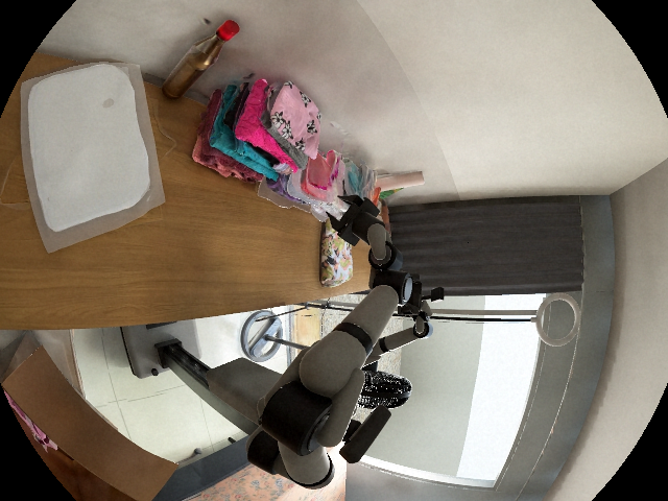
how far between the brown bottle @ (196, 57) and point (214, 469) 2073 millimeters
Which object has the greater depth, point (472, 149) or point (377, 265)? Point (472, 149)
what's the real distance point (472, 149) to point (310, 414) 889 millimeters
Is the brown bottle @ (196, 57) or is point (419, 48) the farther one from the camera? Point (419, 48)
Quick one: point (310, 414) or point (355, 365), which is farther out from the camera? Point (355, 365)
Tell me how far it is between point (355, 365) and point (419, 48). 531 millimeters
